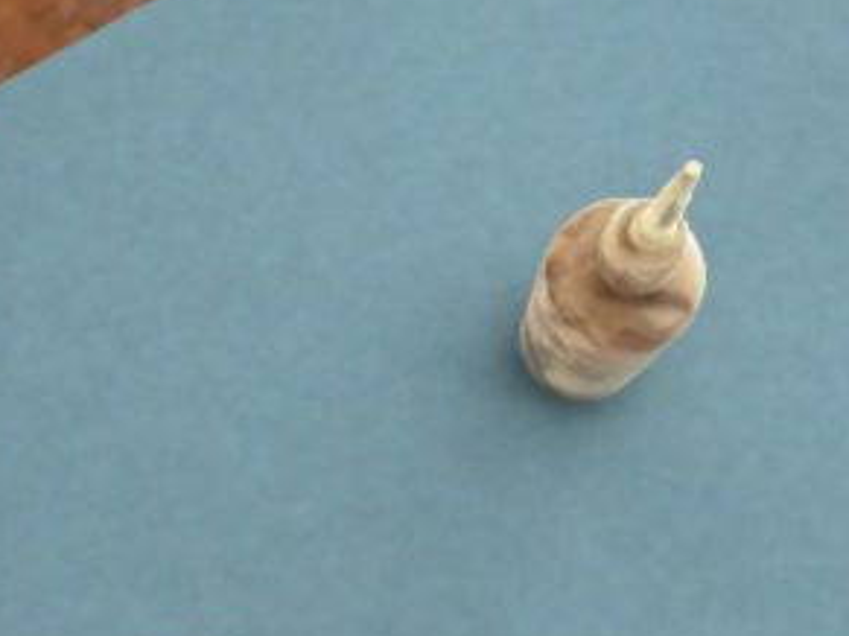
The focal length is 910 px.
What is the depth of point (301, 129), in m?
0.305
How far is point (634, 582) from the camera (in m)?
0.271
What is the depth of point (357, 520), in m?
0.278
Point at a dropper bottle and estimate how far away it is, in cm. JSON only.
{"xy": [558, 342], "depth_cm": 23.0}
